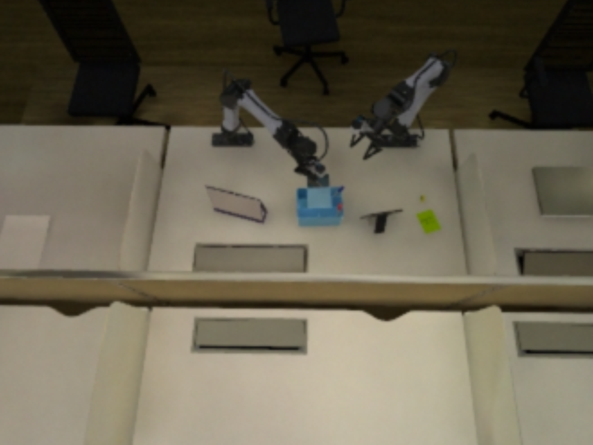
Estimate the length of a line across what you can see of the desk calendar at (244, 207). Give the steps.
True size ≈ 26.1 cm
Opposite edges: (208, 197), (266, 213)
Apparent size = sqrt((266 - 208)^2 + (213 - 197)^2) = 60 px
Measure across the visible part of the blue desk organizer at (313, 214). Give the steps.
True size ≈ 21.8 cm
Opposite edges: (296, 200), (342, 200)
Apparent size = 342 - 296 = 46 px
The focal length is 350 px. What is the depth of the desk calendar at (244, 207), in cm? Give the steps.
Distance = focal length * true size / apparent size = 350 * 26.1 / 60 = 152.2 cm
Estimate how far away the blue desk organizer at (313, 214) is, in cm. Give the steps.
Distance = focal length * true size / apparent size = 350 * 21.8 / 46 = 165.9 cm
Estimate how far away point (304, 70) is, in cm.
306.1
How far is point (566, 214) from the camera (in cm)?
158.0
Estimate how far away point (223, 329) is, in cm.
155.1
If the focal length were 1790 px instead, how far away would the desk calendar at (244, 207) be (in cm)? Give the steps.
Distance = focal length * true size / apparent size = 1790 * 26.1 / 60 = 778.6 cm
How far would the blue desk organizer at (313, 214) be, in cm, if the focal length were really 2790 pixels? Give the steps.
Distance = focal length * true size / apparent size = 2790 * 21.8 / 46 = 1322.2 cm
